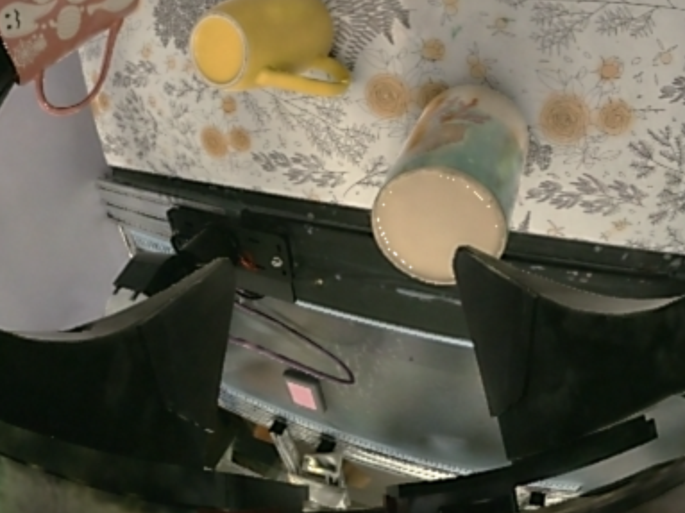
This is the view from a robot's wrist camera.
Estimate the distance between the camera and the yellow mug located at (287, 31). Answer: 0.243 metres
Estimate the distance between the camera and pixel (489, 106). Answer: 0.246 metres
Estimate the distance between the camera and pixel (410, 301). Answer: 0.437 metres
Estimate the distance between the camera and pixel (628, 224). Answer: 0.286 metres
Estimate the distance between the camera and pixel (428, 267). Answer: 0.227 metres
Estimate the distance between the camera and pixel (147, 20). Answer: 0.361 metres
Verify: pixel (583, 299) has smaller depth from the camera than pixel (601, 151). Reply YES or NO. Answer: YES
